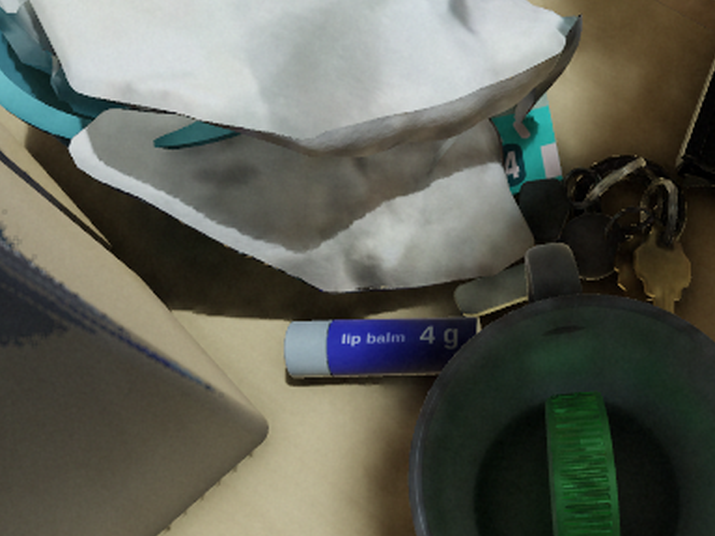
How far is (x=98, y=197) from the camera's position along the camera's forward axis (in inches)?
13.16

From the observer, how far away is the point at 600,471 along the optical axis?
0.594 feet

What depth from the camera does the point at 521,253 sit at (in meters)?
0.27

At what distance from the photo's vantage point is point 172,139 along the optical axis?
226 millimetres

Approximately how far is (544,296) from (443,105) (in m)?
0.06

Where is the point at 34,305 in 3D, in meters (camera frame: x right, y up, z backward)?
(-0.053, -0.007, -0.150)

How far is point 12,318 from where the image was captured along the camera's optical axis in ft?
0.49

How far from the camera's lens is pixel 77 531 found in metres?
0.23

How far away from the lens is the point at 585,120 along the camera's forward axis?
298 millimetres

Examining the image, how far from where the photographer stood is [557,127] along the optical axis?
0.984 ft

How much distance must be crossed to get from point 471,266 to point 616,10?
0.15 m

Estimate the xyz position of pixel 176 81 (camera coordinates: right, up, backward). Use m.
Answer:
(-0.038, 0.043, -0.194)

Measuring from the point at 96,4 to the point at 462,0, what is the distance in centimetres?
9.6
